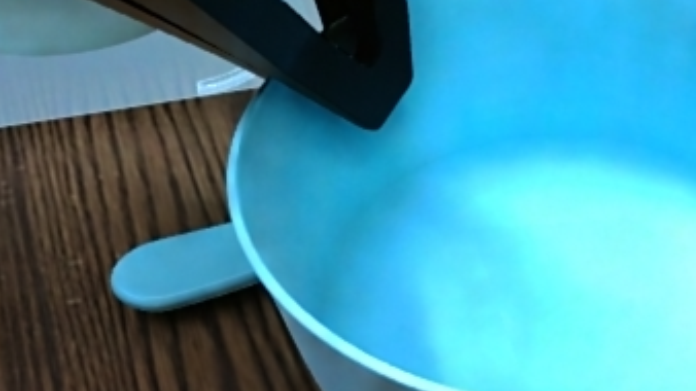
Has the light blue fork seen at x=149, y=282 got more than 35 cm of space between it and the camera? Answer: No
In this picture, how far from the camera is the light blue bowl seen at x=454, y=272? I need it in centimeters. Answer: Roughly 23.3 cm
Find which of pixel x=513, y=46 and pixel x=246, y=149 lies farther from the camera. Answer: Pixel x=513, y=46
